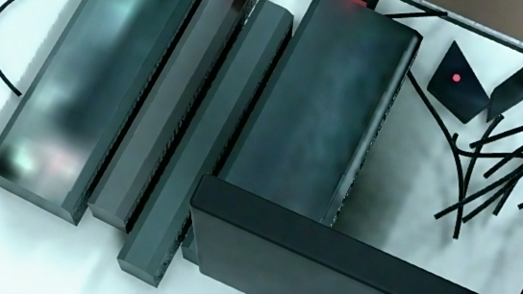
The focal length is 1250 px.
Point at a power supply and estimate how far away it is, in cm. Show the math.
Location: (210, 125)
Opposite edges: (134, 276), (280, 5)
Span in the image = sqrt((280 - 134)**2 + (276 - 5)**2) = 308 px
True span ~ 27.6 cm
Depth = focal length * true span / span in the image = 1250 * 27.6 / 308 = 112.0 cm
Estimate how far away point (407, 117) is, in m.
1.160
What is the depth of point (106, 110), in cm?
110.4
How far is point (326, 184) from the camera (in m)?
1.078
